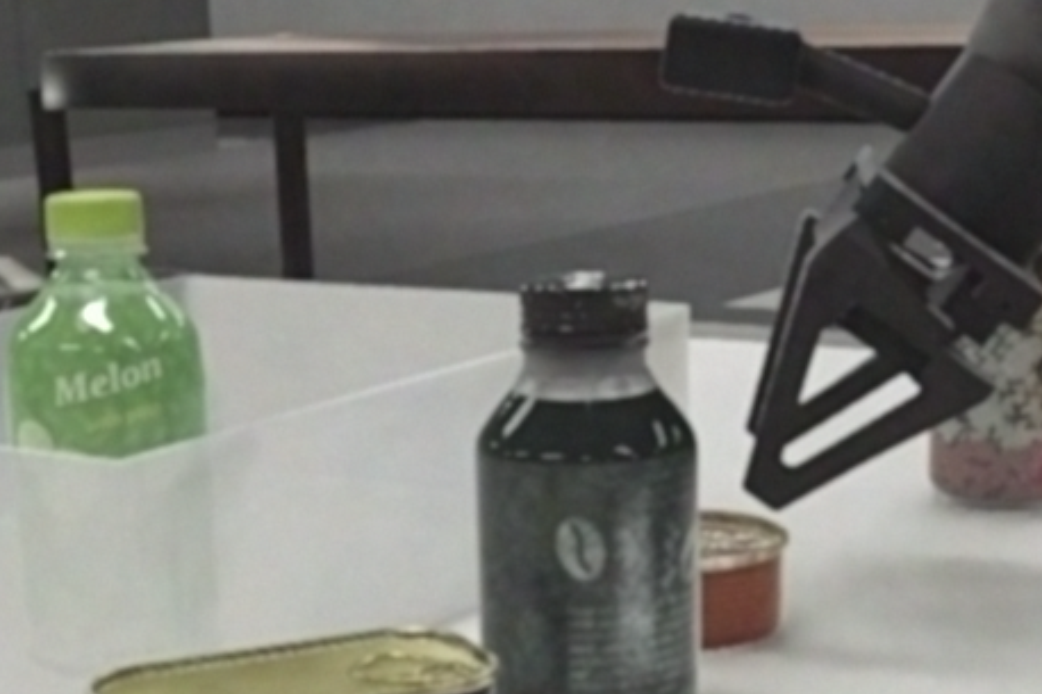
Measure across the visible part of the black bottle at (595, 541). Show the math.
Actual size ~ 6.4 cm
Opposite edges: (475, 541), (697, 541)
Size in pixels = 697 - 475 = 222 px
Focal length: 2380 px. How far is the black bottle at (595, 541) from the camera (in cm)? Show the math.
Depth = focal length * actual size / size in pixels = 2380 * 6.4 / 222 = 68.6 cm
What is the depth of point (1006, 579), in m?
0.85
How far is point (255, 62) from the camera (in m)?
2.12
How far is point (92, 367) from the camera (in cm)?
72.9
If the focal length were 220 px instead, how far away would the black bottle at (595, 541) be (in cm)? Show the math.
Depth = focal length * actual size / size in pixels = 220 * 6.4 / 222 = 6.3 cm
